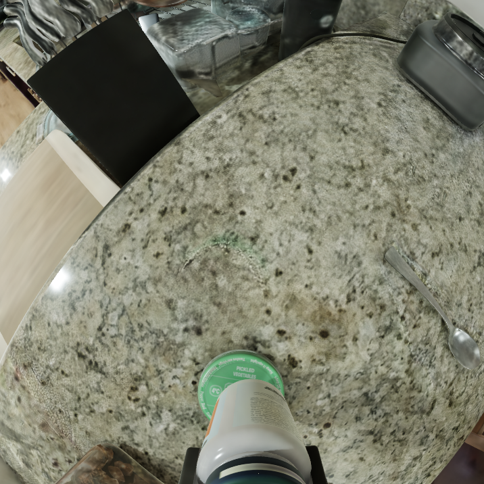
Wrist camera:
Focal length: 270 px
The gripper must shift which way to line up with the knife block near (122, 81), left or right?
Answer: left
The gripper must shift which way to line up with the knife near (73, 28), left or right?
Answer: left
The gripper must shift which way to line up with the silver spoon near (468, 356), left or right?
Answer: right
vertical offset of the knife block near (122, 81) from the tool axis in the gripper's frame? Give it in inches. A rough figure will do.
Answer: 11in up
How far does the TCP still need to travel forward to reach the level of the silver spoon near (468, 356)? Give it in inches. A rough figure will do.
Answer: 4in
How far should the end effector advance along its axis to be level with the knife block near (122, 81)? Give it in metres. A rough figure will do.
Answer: 0.14m
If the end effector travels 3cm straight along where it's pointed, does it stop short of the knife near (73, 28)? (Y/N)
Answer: Y
